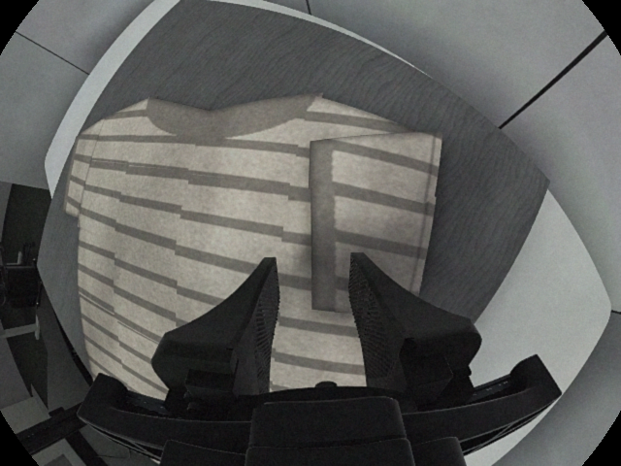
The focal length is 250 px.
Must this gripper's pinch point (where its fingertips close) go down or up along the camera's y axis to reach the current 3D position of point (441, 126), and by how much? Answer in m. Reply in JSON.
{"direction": "up", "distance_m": 0.090}

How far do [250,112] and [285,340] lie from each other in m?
0.155

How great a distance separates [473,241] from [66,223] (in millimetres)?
414

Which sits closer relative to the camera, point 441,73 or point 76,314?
point 76,314

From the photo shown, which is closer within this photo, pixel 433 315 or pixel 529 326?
pixel 433 315

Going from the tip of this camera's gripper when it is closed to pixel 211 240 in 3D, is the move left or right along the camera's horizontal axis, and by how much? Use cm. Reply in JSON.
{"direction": "left", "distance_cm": 6.8}

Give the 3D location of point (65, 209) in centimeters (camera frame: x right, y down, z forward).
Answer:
(-30.2, -2.9, 19.5)

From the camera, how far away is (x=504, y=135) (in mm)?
130

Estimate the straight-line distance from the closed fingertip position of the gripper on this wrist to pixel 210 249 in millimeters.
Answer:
79

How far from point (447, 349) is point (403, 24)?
415 mm

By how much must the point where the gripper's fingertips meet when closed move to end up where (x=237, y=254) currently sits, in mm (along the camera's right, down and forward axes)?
(-49, -5, 33)

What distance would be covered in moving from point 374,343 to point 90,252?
0.268 m

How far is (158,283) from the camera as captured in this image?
0.534ft

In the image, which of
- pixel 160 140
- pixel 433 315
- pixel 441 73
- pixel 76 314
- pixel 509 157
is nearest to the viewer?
pixel 433 315

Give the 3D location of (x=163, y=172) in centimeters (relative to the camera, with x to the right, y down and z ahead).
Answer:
(-11.5, -4.8, 16.6)

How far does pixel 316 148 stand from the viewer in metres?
0.142

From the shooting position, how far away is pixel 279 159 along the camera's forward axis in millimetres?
150

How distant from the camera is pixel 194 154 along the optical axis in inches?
6.35

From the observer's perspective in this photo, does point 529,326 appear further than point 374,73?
Yes

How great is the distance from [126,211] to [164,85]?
0.124 m

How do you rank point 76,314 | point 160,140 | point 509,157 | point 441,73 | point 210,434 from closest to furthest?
point 210,434
point 509,157
point 160,140
point 76,314
point 441,73

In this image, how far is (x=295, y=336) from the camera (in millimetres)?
144

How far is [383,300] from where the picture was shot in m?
0.072

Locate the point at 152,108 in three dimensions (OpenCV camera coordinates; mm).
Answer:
(-144, -114, 173)

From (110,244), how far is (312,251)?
7.46 inches

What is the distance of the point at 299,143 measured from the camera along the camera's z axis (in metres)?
0.148

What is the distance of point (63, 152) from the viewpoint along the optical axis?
1.169ft
